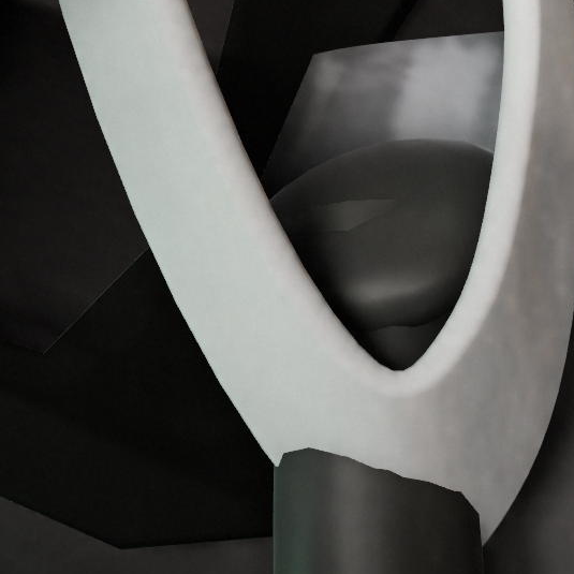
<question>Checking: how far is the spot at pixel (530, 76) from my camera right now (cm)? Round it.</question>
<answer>That's 10 cm.</answer>
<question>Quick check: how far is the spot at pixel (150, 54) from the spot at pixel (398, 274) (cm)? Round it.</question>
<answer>That's roughly 3 cm.</answer>
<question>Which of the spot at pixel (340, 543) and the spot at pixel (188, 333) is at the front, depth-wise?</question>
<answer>Going with the spot at pixel (340, 543).</answer>
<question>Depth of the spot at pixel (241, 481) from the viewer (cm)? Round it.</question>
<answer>It's roughly 14 cm from the lens.</answer>
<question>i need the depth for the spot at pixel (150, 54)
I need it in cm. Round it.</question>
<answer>I'd say 10 cm.</answer>
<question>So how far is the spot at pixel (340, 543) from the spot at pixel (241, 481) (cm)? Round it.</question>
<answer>3 cm or so.</answer>
